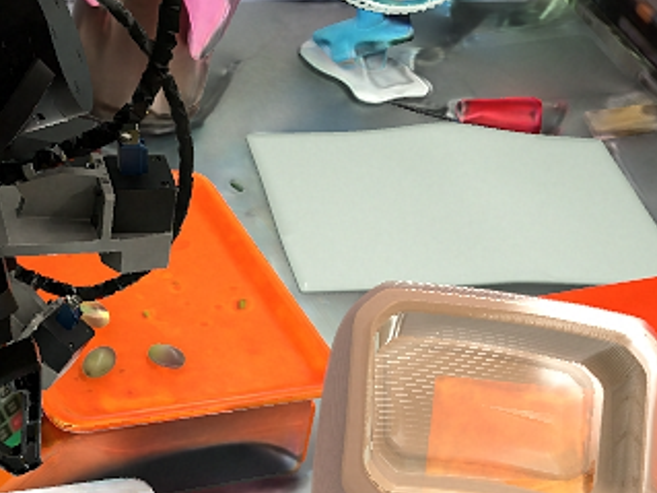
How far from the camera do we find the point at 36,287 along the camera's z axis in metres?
1.26

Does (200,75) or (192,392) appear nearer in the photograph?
(192,392)

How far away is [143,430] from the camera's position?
141.7cm

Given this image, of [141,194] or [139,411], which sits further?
[139,411]

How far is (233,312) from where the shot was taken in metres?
1.50

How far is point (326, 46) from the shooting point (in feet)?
6.85

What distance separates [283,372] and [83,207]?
585 millimetres

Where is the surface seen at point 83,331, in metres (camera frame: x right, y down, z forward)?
(-0.159, 0.055, 1.268)

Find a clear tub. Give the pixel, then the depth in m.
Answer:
(637, 452), 1.242 m

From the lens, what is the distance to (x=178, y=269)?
5.035 ft

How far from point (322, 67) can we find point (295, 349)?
2.175 feet

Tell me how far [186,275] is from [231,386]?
0.451ft

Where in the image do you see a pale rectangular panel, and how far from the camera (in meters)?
[398, 201], 1.876 meters

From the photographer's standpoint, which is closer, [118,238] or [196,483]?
[118,238]

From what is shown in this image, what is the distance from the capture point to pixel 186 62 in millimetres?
1896

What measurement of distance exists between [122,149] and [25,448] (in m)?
0.14

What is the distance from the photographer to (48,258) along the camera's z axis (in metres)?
1.51

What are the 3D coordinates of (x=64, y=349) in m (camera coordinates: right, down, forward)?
(-0.169, 0.066, 1.252)

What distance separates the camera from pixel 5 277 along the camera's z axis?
84.8 cm
